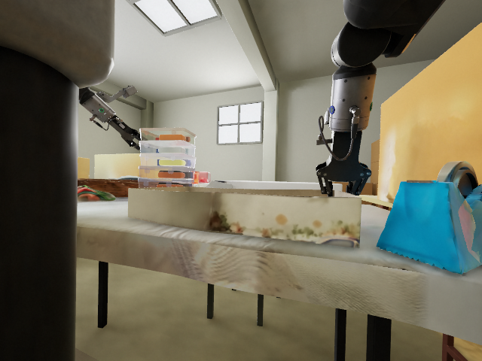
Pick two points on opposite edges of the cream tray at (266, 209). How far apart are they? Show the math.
Real size ≈ 41.8 cm
Edge pixels: (128, 195), (360, 220)
Apparent size = √((360 − 128)² + (220 − 195)²) = 233 px
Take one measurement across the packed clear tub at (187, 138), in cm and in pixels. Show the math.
Real size ≈ 17.7 cm
Edge pixels: (140, 132), (195, 136)
Apparent size = √((195 − 140)² + (136 − 132)²) = 55 px
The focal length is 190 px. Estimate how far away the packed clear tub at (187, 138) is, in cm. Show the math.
Depth = focal length × real size / apparent size = 190 × 17.7 / 55 = 61.1 cm
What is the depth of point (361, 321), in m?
1.05
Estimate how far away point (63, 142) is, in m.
0.21
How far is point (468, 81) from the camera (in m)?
0.37
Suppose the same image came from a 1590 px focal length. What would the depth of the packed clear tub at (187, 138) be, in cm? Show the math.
Depth = focal length × real size / apparent size = 1590 × 17.7 / 55 = 511.7 cm
